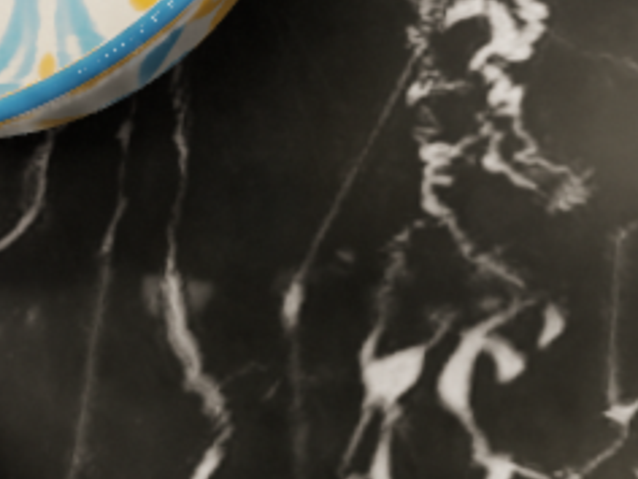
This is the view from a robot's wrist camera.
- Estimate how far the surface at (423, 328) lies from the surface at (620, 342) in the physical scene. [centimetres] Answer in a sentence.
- The distance separating the surface at (620, 342) and the surface at (423, 328) is roughly 3 cm.
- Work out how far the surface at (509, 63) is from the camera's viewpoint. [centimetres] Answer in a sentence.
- Looking through the camera, the surface at (509, 63) is about 21 cm away.
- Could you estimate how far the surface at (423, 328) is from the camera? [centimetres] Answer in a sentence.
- The distance between the lens and the surface at (423, 328) is 20 cm.
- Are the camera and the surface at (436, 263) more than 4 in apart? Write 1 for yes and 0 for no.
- 1
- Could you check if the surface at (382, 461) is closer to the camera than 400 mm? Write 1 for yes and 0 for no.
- 1
